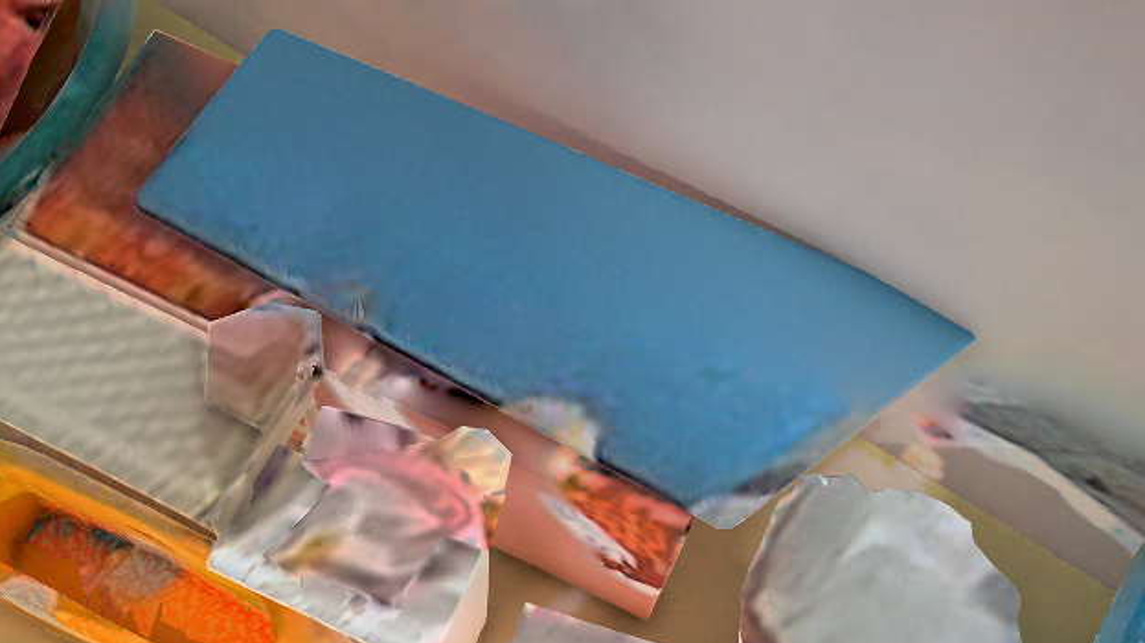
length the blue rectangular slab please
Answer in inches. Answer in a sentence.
The longest measurement of the blue rectangular slab is around 12.9 inches.

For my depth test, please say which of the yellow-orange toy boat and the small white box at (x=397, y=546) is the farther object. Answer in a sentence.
Between the small white box at (x=397, y=546) and the yellow-orange toy boat, the one that lies farther from the camera is the yellow-orange toy boat.

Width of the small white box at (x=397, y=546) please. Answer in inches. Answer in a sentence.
The breadth of the small white box at (x=397, y=546) is about 4.1 inches.

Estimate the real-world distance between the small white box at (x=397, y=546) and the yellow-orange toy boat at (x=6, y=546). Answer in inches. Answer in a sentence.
From the small white box at (x=397, y=546) to the yellow-orange toy boat at (x=6, y=546) it is 8.9 inches.

